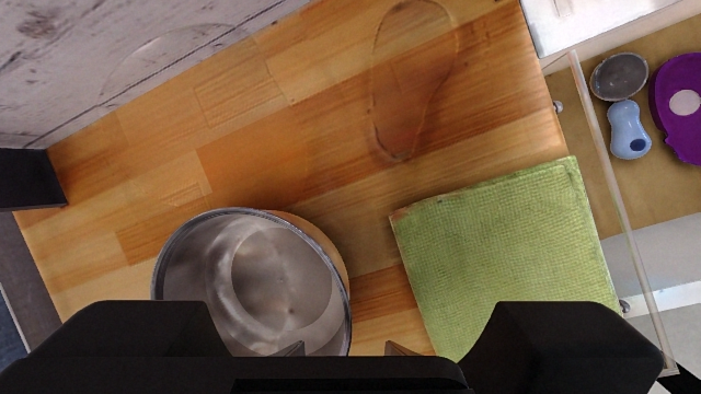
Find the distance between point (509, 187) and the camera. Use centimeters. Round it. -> 15 cm
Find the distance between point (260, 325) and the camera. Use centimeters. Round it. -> 20 cm
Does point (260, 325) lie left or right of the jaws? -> Left
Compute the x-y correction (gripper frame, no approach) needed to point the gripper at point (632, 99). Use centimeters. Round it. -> 23 cm right and 11 cm up
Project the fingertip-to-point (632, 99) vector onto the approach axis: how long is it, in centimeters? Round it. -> 13 cm
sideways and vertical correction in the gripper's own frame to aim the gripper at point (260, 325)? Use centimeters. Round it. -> 6 cm left and 3 cm down
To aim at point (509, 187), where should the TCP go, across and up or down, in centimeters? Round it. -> 9 cm right and 7 cm up
